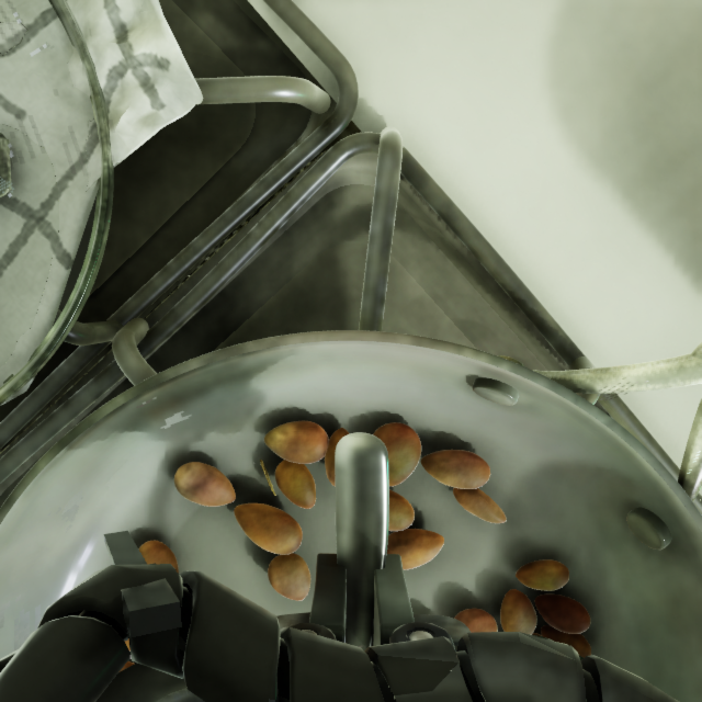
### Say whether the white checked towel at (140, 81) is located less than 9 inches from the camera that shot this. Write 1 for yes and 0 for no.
1

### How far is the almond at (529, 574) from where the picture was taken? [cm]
about 20.5 centimeters

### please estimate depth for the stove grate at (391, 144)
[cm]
about 20.1 centimeters

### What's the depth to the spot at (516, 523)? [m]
about 0.209 meters

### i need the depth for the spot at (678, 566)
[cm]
about 18.4 centimeters

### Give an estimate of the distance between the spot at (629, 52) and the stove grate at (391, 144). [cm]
about 9.4 centimeters

